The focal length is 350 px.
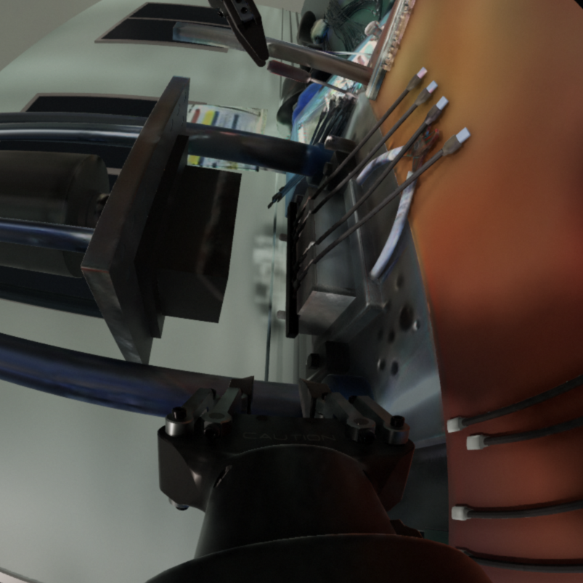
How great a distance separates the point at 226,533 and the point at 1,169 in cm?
39.3

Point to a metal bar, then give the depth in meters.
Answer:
[361, 70], 0.353 meters

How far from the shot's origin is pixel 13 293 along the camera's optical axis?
31.8 cm

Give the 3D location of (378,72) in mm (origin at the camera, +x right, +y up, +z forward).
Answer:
(102, 246, 328)

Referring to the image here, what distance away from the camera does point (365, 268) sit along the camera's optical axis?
1.071 ft

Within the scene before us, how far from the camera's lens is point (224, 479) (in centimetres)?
7.9

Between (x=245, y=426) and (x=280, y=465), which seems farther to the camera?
(x=245, y=426)

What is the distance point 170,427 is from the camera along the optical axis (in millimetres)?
104

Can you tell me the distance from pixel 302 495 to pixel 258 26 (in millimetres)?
286

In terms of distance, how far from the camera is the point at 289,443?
11.1 cm

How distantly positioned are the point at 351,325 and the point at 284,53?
318 millimetres

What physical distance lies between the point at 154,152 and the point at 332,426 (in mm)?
244

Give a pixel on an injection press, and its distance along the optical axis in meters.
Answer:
(1, 202), 0.250 meters

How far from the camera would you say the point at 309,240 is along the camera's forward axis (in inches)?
14.21

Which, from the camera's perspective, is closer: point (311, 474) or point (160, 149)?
point (311, 474)

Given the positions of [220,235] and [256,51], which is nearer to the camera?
[256,51]

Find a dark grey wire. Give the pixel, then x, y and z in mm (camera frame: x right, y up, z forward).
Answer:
[573,504], at (117, -86, 89)

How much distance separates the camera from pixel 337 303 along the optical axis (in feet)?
1.15

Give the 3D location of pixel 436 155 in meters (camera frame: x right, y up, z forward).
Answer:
(0.105, 0.096, 0.219)

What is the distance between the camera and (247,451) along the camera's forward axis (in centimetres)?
8.7
